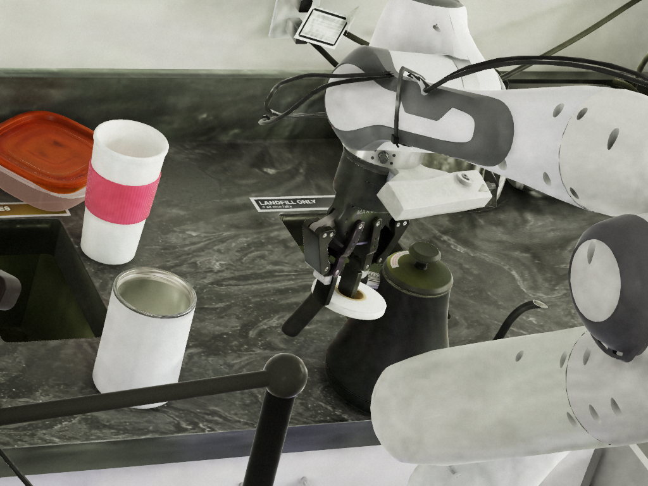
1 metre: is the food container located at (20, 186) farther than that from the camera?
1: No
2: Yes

2

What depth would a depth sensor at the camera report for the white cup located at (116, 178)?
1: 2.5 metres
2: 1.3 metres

1

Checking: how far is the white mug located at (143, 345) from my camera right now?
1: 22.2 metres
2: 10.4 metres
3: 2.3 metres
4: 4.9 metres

3

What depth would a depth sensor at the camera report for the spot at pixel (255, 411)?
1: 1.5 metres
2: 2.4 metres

2

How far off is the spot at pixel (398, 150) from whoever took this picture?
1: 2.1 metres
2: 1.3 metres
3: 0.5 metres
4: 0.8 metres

1

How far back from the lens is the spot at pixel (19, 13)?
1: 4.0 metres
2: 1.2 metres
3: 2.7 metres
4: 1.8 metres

3

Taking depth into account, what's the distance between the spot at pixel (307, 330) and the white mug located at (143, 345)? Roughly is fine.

0.3 metres

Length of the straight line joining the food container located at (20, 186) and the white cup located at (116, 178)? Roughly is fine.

0.2 metres

